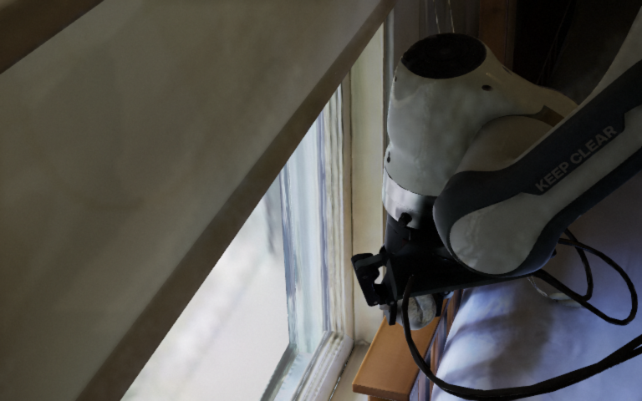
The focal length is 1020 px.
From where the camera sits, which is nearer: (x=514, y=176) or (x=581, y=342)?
(x=514, y=176)

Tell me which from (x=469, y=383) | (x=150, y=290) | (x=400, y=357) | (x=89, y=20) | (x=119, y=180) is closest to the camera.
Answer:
(x=89, y=20)

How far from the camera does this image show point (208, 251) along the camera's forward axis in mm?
708

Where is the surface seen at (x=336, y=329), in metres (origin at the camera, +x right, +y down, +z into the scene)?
(0.022, 0.186, 1.462)

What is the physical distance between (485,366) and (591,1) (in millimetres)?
994

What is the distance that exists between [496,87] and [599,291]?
68.5 cm

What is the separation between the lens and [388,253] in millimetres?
1005

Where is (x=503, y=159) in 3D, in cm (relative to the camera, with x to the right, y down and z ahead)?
(14.3, -3.2, 79.3)

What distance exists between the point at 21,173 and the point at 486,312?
3.266 feet

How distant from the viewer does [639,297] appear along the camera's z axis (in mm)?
1423

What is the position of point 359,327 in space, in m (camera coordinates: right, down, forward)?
(0.057, 0.187, 1.502)

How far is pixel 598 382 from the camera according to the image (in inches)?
49.79

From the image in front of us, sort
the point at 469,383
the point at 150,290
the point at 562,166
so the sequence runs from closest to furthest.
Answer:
the point at 150,290 → the point at 562,166 → the point at 469,383

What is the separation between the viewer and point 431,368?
4.588ft

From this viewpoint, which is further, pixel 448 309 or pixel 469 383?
pixel 448 309

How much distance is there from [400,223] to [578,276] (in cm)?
61.8

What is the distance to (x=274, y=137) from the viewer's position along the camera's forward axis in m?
0.83

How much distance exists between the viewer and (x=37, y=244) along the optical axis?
0.52 m

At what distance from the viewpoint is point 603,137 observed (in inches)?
27.72

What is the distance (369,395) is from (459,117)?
396 millimetres

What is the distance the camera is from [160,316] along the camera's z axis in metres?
0.64

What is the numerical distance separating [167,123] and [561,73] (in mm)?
1286
